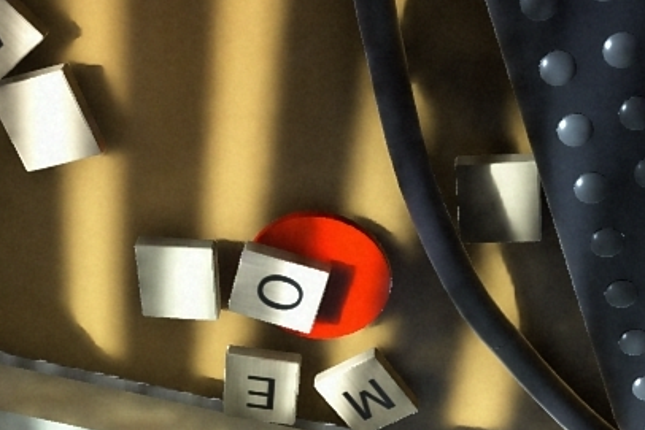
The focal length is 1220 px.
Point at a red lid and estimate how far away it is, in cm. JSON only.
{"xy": [336, 240], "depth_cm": 27.3}
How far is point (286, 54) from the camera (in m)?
0.25
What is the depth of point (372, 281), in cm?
27.9
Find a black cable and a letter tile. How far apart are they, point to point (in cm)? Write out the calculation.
Black cable: at (440, 243), depth ≈ 25.9 cm
Letter tile: at (296, 287), depth ≈ 27.6 cm
Difference in the image plane ≈ 3.3 cm
Depth difference = 27.6 - 25.9 = 1.7 cm
Straight-line distance = √(difference in the image plane² + depth difference²) = √(3.3² + 1.7²) = 3.7 cm
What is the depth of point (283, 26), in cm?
24.7
